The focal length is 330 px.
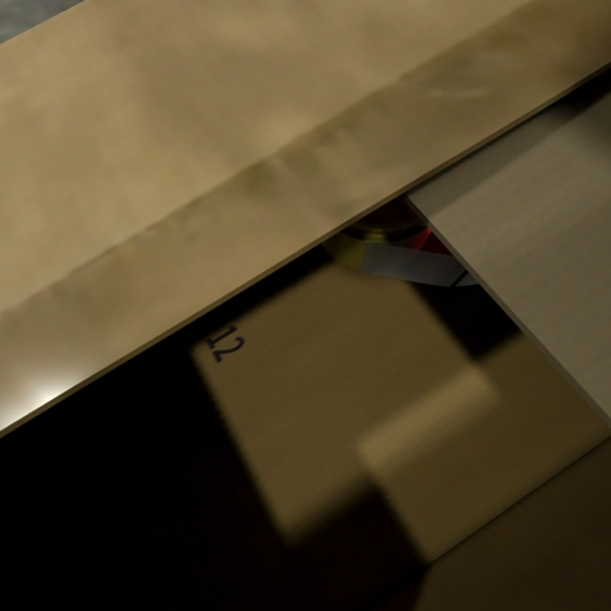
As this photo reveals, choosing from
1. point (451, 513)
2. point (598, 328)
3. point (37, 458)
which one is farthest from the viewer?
point (37, 458)

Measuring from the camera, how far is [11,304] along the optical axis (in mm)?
87

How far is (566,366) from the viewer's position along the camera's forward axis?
88 millimetres

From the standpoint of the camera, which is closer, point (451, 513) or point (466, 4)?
point (466, 4)

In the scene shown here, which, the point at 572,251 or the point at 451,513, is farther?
the point at 451,513

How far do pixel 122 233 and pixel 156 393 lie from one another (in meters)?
0.187

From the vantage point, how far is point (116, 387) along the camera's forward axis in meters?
0.249

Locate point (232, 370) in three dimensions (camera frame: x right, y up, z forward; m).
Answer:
(-0.056, -0.050, 0.246)

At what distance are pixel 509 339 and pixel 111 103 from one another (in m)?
0.265

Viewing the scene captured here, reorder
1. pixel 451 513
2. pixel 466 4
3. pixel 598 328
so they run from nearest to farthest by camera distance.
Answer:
pixel 598 328 → pixel 466 4 → pixel 451 513

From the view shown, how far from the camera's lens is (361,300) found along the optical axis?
0.841ft

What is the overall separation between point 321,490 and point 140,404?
0.481 feet

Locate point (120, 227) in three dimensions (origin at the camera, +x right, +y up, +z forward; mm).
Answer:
(-54, 23, 92)

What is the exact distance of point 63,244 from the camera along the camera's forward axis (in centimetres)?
9.2

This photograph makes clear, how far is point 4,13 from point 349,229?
59.2 cm

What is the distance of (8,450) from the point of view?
240mm

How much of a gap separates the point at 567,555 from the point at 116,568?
257 mm

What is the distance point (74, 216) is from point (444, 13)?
0.134 m

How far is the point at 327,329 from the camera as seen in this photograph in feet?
0.824

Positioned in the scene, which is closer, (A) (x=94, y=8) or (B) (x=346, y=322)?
(A) (x=94, y=8)

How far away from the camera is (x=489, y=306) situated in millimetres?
248

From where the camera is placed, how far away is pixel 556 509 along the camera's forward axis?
0.182 metres

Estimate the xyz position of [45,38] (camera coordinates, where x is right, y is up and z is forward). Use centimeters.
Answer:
(-10.1, 10.3, 12.2)
